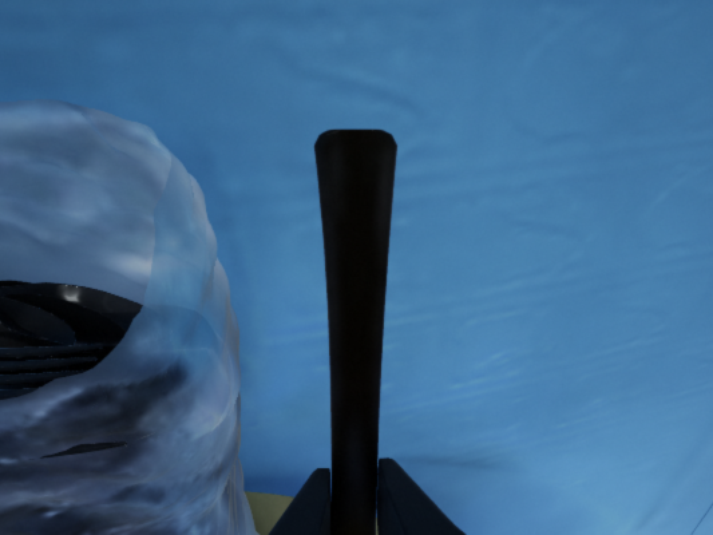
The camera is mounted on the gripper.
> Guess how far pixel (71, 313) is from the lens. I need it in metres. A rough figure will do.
~0.15 metres.
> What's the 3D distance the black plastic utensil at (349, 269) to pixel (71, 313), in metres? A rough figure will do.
~0.11 metres.
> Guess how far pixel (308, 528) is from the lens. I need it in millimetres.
~70 millimetres.
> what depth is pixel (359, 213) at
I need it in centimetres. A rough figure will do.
~8 centimetres.
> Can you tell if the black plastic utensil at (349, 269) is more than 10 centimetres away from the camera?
Nope.
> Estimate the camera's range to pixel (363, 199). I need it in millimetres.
~83 millimetres.
